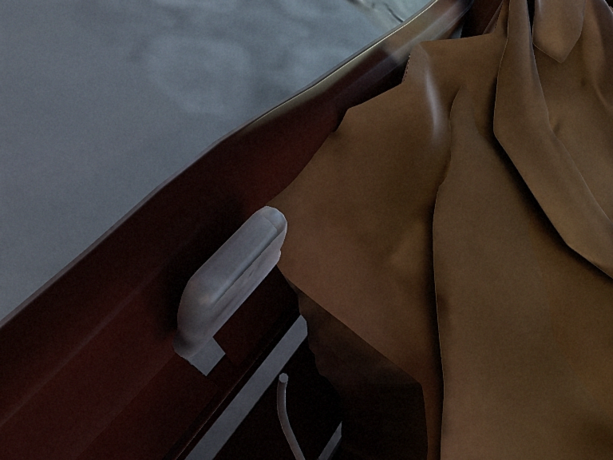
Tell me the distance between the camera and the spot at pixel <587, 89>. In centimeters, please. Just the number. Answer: 36.3
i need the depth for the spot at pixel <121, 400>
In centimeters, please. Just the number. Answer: 21.3
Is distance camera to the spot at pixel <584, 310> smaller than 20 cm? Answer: No.
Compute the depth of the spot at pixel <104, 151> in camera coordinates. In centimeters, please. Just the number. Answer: 88.0
